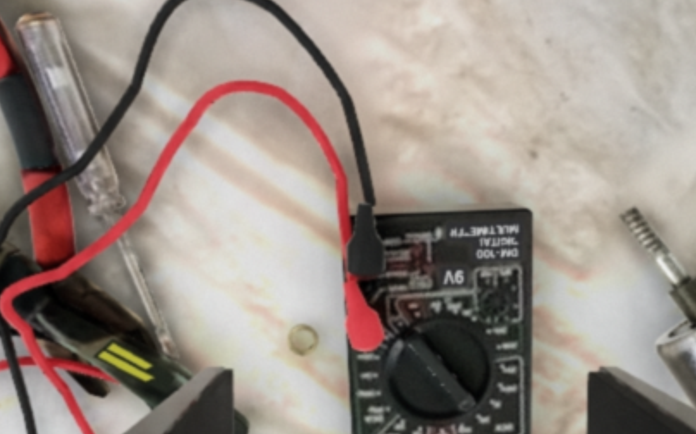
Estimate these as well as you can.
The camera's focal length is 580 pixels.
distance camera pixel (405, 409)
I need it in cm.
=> 21.3 centimetres.
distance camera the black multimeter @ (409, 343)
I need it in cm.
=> 20.6 centimetres.
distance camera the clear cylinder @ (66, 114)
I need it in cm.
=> 21.0 centimetres.
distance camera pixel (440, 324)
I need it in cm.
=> 20.9 centimetres.
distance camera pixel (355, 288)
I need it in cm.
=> 19.3 centimetres.
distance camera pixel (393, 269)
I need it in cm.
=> 20.6 centimetres.
